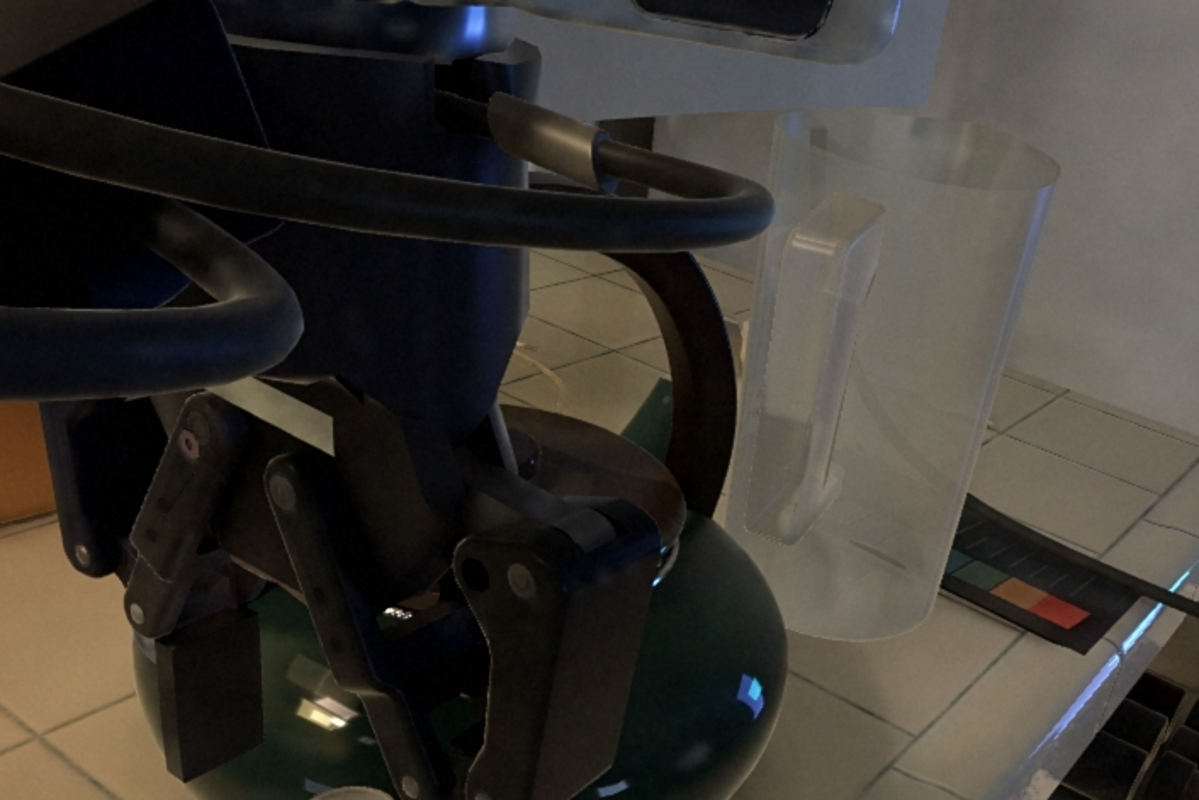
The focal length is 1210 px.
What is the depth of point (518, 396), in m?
0.718
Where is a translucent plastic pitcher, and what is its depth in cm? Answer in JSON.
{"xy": [934, 311], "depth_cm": 45.9}
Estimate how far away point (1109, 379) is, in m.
0.900
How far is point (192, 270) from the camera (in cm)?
9.3
